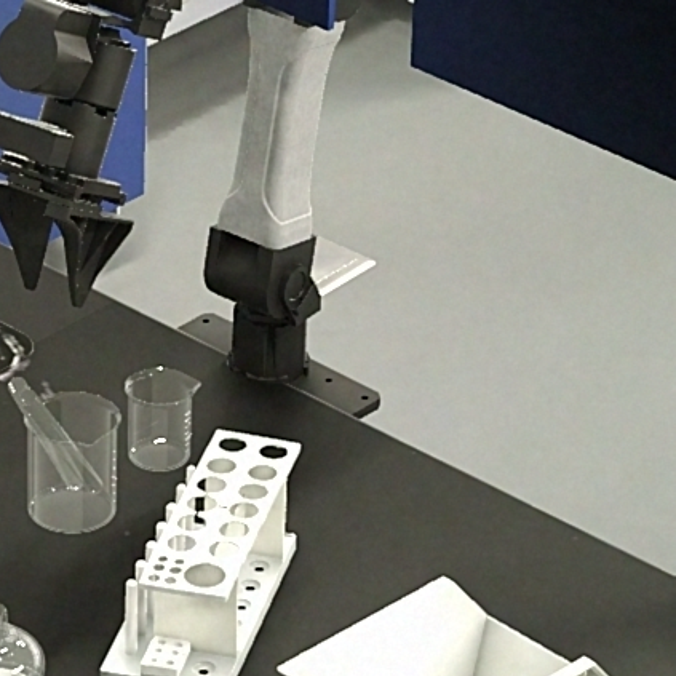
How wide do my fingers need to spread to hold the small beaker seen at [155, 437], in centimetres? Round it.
Roughly 5 cm.
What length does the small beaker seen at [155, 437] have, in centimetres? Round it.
Roughly 9 cm.
